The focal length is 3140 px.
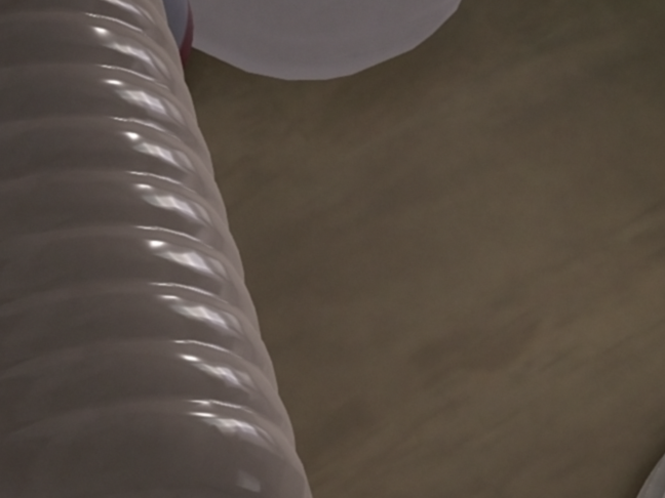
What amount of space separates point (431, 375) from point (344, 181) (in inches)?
1.53

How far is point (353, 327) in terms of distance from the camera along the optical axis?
1.616 ft

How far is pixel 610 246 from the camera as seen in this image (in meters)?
0.508

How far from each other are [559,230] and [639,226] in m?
0.013

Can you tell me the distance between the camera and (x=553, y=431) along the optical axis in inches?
19.13

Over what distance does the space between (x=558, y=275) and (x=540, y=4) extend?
2.21 inches

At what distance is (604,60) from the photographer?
53.0cm

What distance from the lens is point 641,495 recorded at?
47.6cm

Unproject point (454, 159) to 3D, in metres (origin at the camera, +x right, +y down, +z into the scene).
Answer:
(0.020, -0.015, 0.514)

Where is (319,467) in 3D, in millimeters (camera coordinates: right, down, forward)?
(-2, 33, 477)

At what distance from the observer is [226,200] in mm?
504

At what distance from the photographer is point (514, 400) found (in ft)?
1.602

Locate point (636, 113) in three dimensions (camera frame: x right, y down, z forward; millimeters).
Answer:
(51, -23, 524)

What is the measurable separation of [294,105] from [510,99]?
37 millimetres

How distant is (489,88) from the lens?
524 mm

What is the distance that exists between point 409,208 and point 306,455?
51 mm

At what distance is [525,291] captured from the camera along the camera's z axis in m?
0.501

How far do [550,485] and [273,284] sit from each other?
0.055 m
